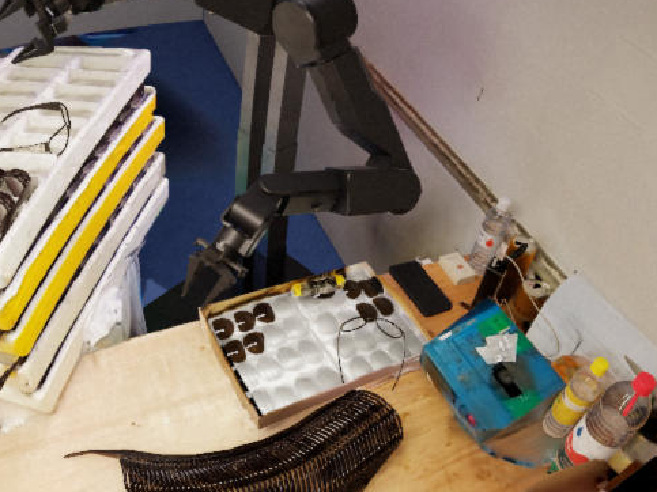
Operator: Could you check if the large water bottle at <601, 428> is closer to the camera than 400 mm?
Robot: no
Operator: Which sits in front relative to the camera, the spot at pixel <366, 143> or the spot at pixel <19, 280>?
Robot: the spot at pixel <19, 280>
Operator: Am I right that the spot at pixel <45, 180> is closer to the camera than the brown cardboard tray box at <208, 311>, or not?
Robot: yes
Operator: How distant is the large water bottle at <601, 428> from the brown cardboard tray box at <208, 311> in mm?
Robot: 823 mm
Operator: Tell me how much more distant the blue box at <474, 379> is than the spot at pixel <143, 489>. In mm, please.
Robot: 178 mm
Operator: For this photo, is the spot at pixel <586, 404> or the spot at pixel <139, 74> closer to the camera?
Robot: the spot at pixel <586, 404>
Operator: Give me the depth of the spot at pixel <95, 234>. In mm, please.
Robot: 1140 mm
